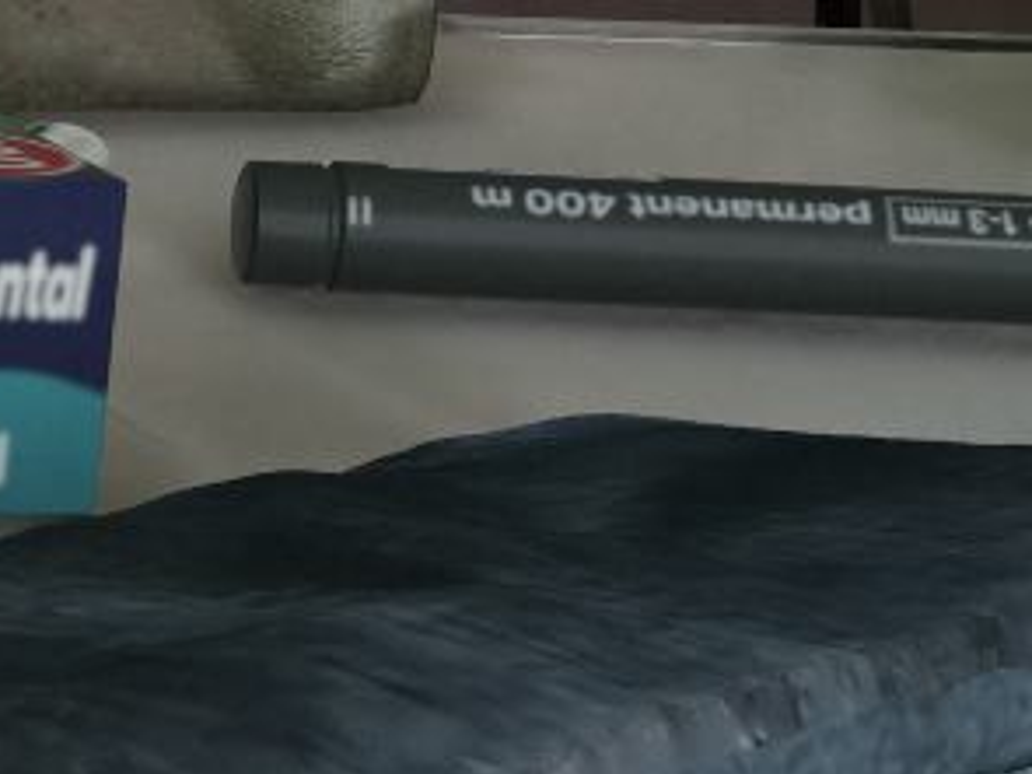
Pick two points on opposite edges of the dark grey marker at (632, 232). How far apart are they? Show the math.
Real size ≈ 1.5 cm
Endpoints: (629, 307), (635, 175)
Size in the image = √((635 − 629)² + (307 − 175)²) = 132 px
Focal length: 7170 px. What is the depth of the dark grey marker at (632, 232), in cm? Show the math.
Depth = focal length × real size / size in the image = 7170 × 1.5 / 132 = 81.5 cm
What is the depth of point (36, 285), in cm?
67.3
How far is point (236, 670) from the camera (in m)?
0.515
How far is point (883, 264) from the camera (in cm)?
80.5
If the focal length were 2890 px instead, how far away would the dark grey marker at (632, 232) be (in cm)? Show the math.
Depth = focal length × real size / size in the image = 2890 × 1.5 / 132 = 32.8 cm
